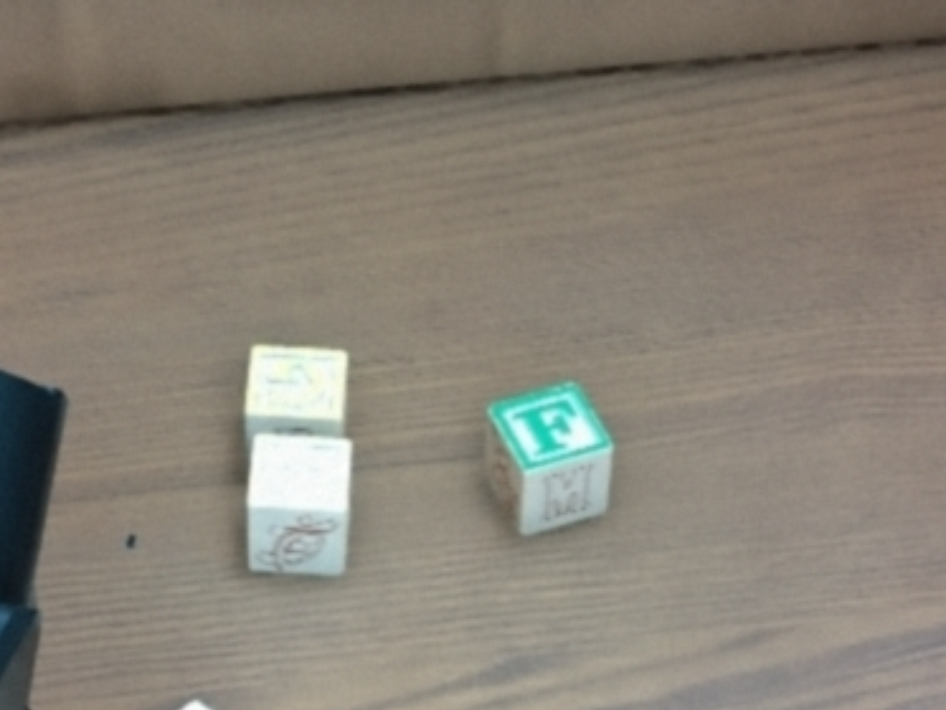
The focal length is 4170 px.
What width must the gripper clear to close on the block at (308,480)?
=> 0.1 ft.
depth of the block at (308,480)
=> 4.1 ft.
